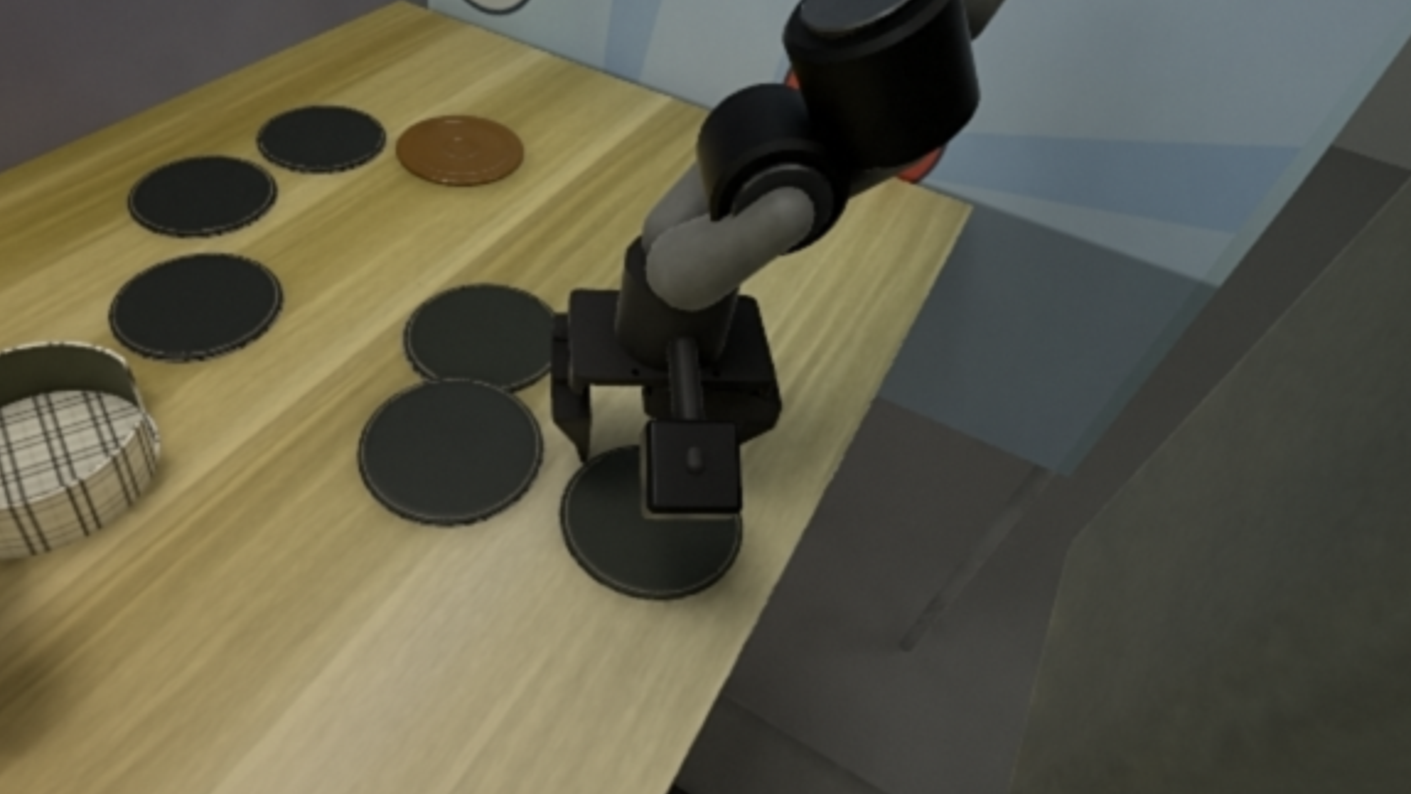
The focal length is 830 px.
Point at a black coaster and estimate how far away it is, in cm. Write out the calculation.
Location: (411, 453)
Edges: (356, 452), (542, 452)
Span in the image = 542 - 356 = 186 px
Actual span ~ 10.6 cm
Depth = focal length * actual span / span in the image = 830 * 10.6 / 186 = 47.3 cm
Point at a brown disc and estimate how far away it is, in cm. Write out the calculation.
Location: (470, 151)
Edges: (395, 151), (522, 151)
Span in the image = 522 - 395 = 127 px
Actual span ~ 10.5 cm
Depth = focal length * actual span / span in the image = 830 * 10.5 / 127 = 68.6 cm
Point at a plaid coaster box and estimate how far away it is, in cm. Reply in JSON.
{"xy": [47, 414], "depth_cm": 47.2}
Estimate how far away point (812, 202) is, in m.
0.335
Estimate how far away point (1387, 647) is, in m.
0.170
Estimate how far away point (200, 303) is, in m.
0.543
